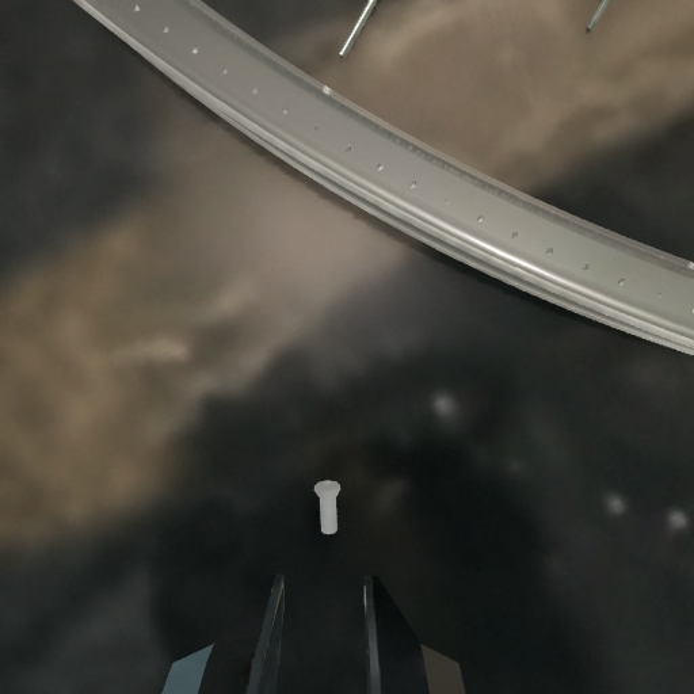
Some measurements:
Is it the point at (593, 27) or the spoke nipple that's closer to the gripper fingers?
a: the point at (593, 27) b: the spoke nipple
b: the spoke nipple

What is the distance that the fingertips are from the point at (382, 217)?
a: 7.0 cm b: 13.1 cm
a: 7.0 cm

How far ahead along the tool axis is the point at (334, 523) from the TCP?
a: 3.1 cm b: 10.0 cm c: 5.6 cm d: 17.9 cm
a: 3.1 cm

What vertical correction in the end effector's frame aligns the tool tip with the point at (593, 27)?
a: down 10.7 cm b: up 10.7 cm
b: up 10.7 cm

